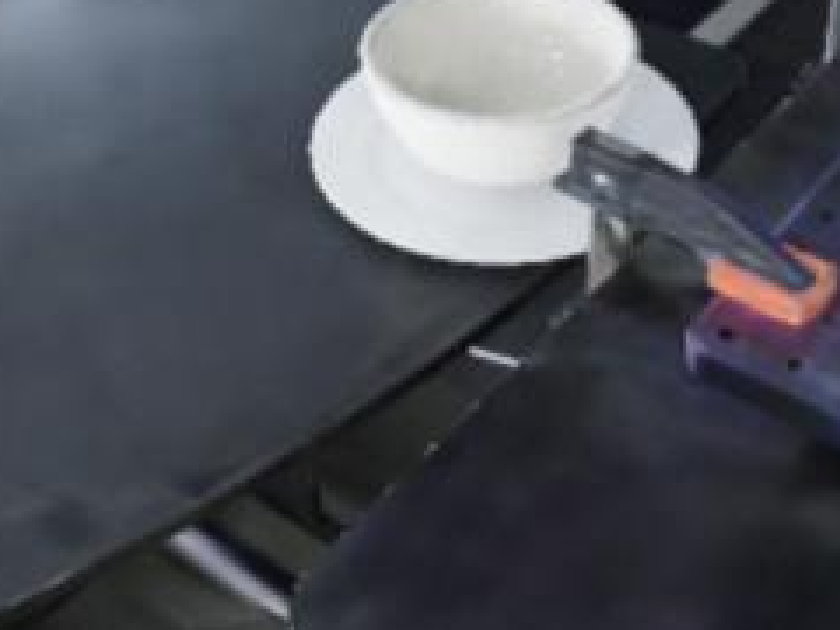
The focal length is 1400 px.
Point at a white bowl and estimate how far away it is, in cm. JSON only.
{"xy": [533, 33], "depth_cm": 72.1}
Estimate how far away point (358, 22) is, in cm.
80.4
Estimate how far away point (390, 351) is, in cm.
59.1
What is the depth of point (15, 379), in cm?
57.8
